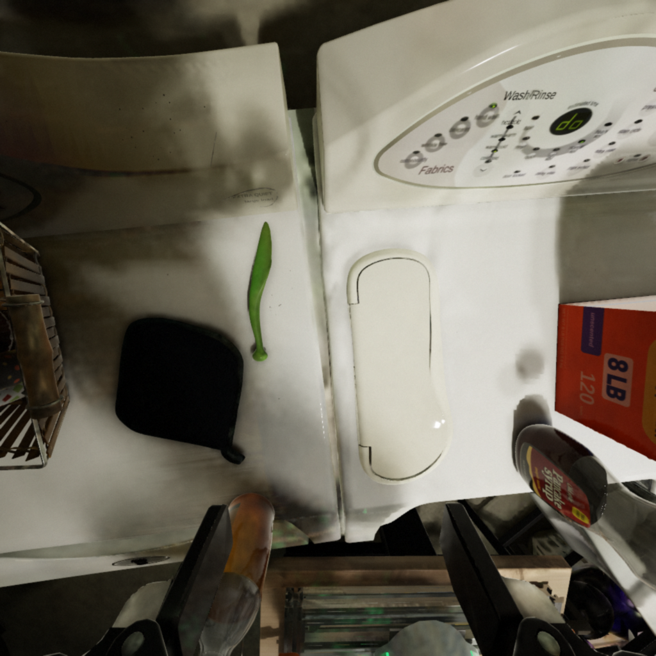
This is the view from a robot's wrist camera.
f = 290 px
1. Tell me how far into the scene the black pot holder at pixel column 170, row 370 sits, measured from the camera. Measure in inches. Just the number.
14.4
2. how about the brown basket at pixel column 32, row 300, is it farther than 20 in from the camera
nope
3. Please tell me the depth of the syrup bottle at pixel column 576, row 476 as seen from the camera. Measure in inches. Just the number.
12.8
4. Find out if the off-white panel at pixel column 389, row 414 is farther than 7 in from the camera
yep
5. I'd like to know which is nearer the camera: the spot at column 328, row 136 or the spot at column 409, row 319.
spot at column 328, row 136
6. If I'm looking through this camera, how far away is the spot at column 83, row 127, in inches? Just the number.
10.6
